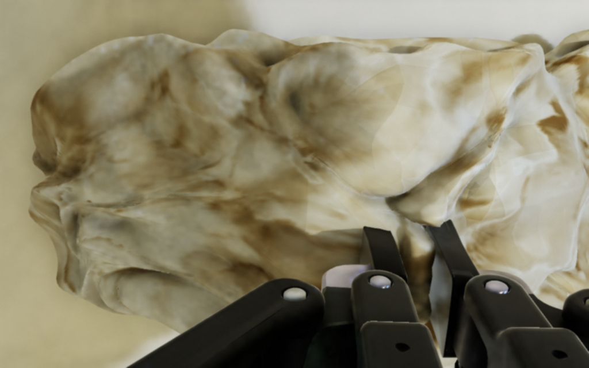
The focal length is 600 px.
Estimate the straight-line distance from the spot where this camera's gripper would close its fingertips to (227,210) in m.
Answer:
0.056

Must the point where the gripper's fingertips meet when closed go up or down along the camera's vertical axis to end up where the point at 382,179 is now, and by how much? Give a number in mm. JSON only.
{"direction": "up", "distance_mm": 20}

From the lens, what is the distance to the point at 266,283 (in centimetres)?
12.4

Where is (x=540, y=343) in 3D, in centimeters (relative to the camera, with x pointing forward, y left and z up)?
(9.9, -4.1, -2.6)

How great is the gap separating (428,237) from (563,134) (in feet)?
0.202

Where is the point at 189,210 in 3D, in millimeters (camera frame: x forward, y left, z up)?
(194, 34, -9)

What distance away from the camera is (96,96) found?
0.587 ft

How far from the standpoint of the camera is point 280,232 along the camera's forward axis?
0.176 meters

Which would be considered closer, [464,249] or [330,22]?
[464,249]

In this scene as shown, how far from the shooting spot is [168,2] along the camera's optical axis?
0.223 m

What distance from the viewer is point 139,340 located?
0.272 metres

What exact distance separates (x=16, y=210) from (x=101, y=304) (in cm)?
6.5

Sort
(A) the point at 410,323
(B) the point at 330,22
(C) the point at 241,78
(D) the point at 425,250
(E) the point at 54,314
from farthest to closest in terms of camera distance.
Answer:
(E) the point at 54,314, (B) the point at 330,22, (C) the point at 241,78, (D) the point at 425,250, (A) the point at 410,323

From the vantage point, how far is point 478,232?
182mm

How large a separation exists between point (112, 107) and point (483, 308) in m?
0.122

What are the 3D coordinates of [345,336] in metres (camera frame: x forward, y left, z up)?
(0.121, -0.010, -0.031)

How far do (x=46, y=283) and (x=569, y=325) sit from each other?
0.217 metres

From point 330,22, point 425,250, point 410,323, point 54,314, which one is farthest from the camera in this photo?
point 54,314

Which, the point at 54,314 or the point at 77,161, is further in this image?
the point at 54,314

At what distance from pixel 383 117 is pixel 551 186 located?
0.058m

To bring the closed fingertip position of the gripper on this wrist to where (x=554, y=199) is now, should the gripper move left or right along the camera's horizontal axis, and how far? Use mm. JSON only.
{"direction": "right", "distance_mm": 47}

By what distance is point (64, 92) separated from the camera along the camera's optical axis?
0.592 feet

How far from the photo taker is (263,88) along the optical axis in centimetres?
17.2

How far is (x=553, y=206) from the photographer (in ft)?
0.599

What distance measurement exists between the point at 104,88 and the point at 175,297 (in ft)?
0.239

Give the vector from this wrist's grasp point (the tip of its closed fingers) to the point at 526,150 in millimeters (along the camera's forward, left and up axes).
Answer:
(1, -36, 28)
